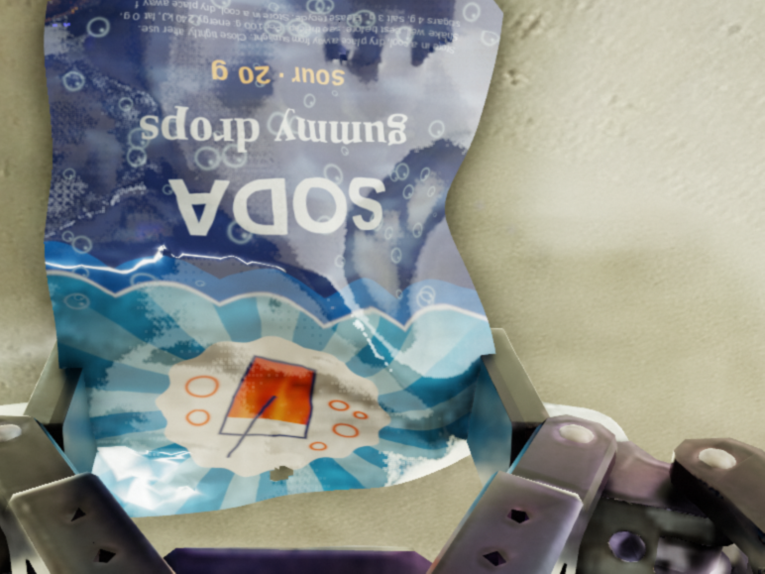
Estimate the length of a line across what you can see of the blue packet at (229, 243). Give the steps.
True span ≈ 7.5 cm
Edge pixels: (43, 243), (454, 243)
Span in pixels = 454 − 43 = 411 px
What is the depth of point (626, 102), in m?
0.179
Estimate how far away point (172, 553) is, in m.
0.117
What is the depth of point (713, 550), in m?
0.132
